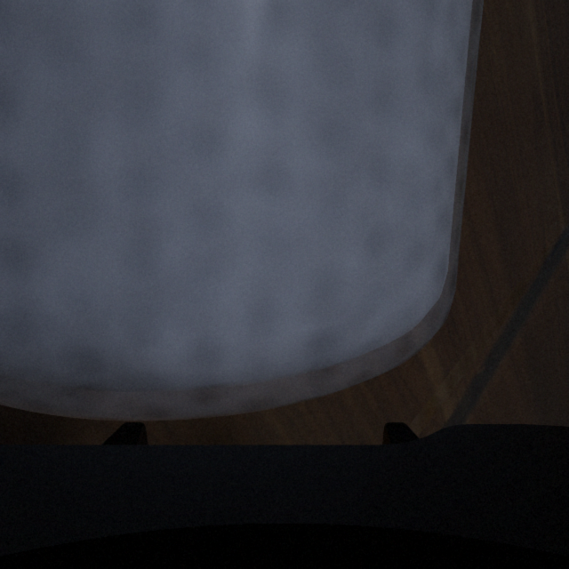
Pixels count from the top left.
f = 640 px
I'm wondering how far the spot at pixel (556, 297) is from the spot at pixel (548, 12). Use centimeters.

Roughly 19.8 cm.

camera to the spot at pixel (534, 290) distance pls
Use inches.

That's 17.3 in.

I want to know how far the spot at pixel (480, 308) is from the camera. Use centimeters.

The spot at pixel (480, 308) sits about 38.4 cm away.

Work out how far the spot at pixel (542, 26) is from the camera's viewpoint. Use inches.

It's 14.8 in away.

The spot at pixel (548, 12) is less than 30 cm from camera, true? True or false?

false

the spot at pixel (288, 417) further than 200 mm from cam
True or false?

true

